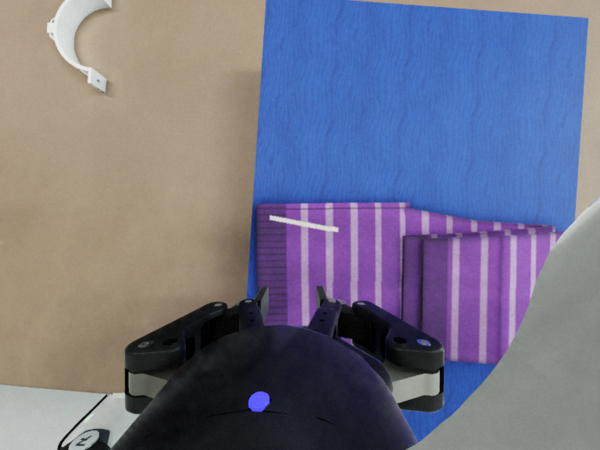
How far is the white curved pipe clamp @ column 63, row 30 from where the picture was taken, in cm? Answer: 32.0
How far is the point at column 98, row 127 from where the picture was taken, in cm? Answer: 33.6
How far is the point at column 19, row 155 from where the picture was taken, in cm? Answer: 33.5
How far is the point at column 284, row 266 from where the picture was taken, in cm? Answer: 23.1
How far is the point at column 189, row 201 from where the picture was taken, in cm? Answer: 33.7
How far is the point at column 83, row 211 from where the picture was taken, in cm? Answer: 33.6
